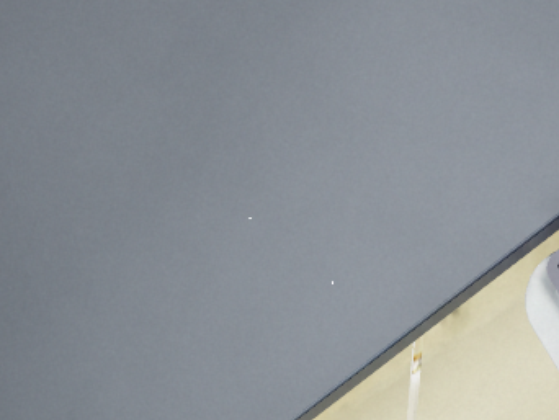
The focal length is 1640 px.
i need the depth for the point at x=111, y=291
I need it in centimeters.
~104.0 centimetres
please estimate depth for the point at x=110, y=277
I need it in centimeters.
~104.3 centimetres
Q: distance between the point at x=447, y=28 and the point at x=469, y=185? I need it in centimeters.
~10.3 centimetres
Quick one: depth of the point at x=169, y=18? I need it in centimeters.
~107.4 centimetres
